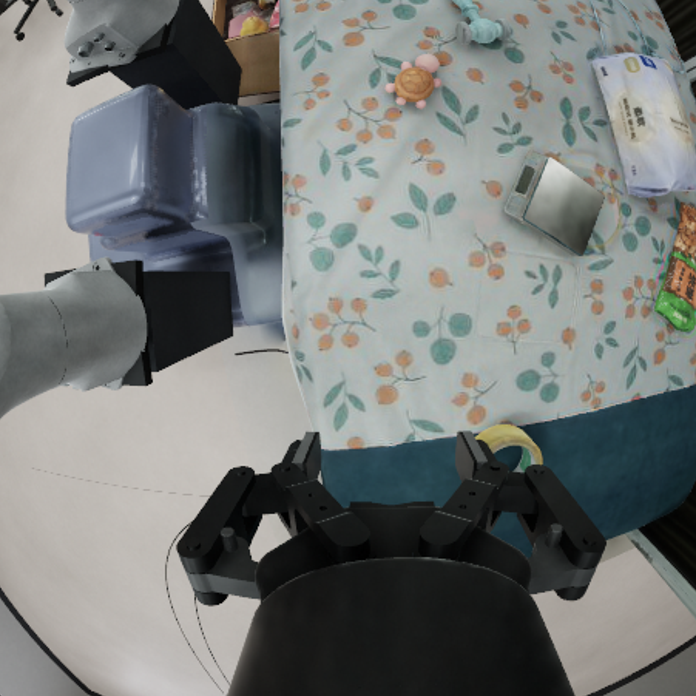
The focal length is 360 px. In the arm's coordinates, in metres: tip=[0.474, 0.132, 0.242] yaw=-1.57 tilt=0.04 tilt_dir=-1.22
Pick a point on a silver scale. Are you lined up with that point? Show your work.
Silver scale: pixel (551, 215)
Where the gripper would land: (376, 352)
Offset right in the picture ≈ 0.216 m
Offset up in the picture ≈ 0.175 m
Picture right, in the arm's axes = (cos(yaw), sin(yaw)) = (cos(-1.57), sin(-1.57)) = (0.001, -1.000)
Picture up, in the arm's axes = (-sin(yaw), cos(yaw)) = (1.000, 0.001)
Move = offset right · picture right + offset up · picture up = 0.216 · (0.001, -1.000) + 0.175 · (1.000, 0.001) = (0.175, -0.216) m
Goal = tip + move = (0.474, 0.132) + (0.175, -0.216) = (0.649, -0.084) m
Length of the move = √(0.175² + (-0.216)²) = 0.278 m
Lined up (within 0.02 m)? 0.278 ≥ 0.02, so no
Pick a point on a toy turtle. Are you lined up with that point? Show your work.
Toy turtle: pixel (417, 81)
Where the gripper would land: (376, 352)
Offset right in the picture ≈ 0.046 m
Offset up in the picture ≈ 0.337 m
Picture right, in the arm's axes = (cos(yaw), sin(yaw)) = (cos(-1.57), sin(-1.57)) = (0.001, -1.000)
Picture up, in the arm's axes = (-sin(yaw), cos(yaw)) = (1.000, 0.001)
Move = offset right · picture right + offset up · picture up = 0.046 · (0.001, -1.000) + 0.337 · (1.000, 0.001) = (0.337, -0.046) m
Goal = tip + move = (0.474, 0.132) + (0.337, -0.046) = (0.811, 0.086) m
Length of the move = √(0.337² + (-0.046)²) = 0.340 m
Lined up (within 0.02 m)? 0.340 ≥ 0.02, so no
